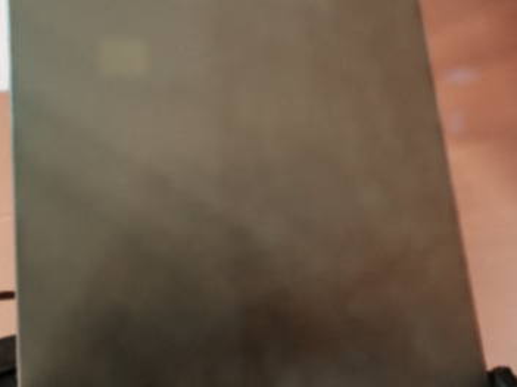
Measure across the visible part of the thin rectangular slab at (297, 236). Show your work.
True size ≈ 7.7 cm
Endpoints: (14, 275), (459, 215)
Apparent size = sqrt((459 - 14)^2 + (275 - 215)^2) = 449 px
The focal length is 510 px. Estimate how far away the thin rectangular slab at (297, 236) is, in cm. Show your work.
Depth = focal length * true size / apparent size = 510 * 7.7 / 449 = 8.7 cm
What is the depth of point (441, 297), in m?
0.084
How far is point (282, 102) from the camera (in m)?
0.091
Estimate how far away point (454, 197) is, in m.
0.087
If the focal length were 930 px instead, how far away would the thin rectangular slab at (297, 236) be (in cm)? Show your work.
Depth = focal length * true size / apparent size = 930 * 7.7 / 449 = 15.9 cm
